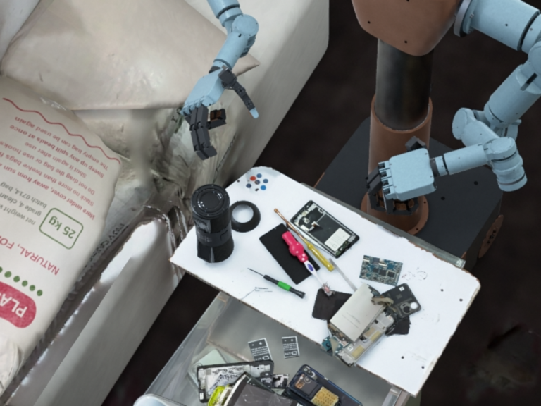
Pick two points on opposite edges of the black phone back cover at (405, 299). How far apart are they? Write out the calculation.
True size ≈ 6.2 cm
Edge pixels: (391, 308), (413, 294)
Size in pixels = √((413 − 391)² + (308 − 294)²) = 26 px
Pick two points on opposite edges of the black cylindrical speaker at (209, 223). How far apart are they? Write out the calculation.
True size ≈ 8.3 cm
Edge pixels: (195, 225), (231, 221)
Size in pixels = √((231 − 195)² + (225 − 221)²) = 36 px
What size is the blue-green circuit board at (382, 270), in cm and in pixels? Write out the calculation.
True size ≈ 9.1 cm
Edge pixels: (361, 266), (399, 274)
Size in pixels = √((399 − 361)² + (274 − 266)²) = 39 px
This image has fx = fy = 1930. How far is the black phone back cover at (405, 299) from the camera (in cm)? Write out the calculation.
Depth = focal length × true size / size in pixels = 1930 × 6.2 / 26 = 460.2 cm
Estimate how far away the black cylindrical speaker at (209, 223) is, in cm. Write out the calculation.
Depth = focal length × true size / size in pixels = 1930 × 8.3 / 36 = 445.0 cm
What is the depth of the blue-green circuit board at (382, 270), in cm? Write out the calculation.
Depth = focal length × true size / size in pixels = 1930 × 9.1 / 39 = 450.3 cm
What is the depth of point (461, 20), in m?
4.31
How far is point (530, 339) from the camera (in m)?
5.58
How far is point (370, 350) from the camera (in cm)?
435.6
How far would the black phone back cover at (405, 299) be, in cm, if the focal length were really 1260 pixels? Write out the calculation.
Depth = focal length × true size / size in pixels = 1260 × 6.2 / 26 = 300.5 cm
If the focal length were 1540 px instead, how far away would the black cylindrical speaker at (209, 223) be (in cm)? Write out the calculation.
Depth = focal length × true size / size in pixels = 1540 × 8.3 / 36 = 355.1 cm
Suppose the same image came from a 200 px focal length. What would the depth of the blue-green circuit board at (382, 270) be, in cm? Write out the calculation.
Depth = focal length × true size / size in pixels = 200 × 9.1 / 39 = 46.7 cm
